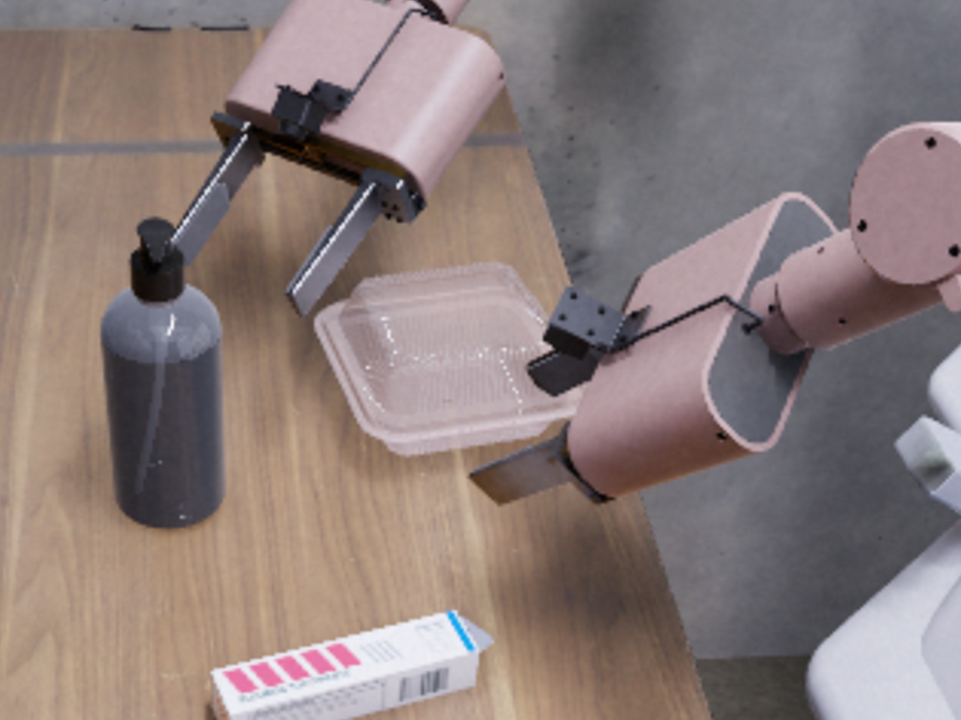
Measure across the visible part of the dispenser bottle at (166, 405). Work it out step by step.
Physical size ≈ 6.7 cm
Edge pixels: (107, 408), (222, 404)
Apparent size = √((222 - 107)² + (408 - 404)²) = 115 px
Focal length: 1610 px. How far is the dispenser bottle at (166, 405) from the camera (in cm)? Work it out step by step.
Depth = focal length × physical size / apparent size = 1610 × 6.7 / 115 = 93.8 cm
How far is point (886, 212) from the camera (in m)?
0.597
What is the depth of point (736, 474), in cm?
192.2
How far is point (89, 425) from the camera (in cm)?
106.2
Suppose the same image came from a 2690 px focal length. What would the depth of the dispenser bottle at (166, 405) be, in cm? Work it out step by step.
Depth = focal length × physical size / apparent size = 2690 × 6.7 / 115 = 156.7 cm
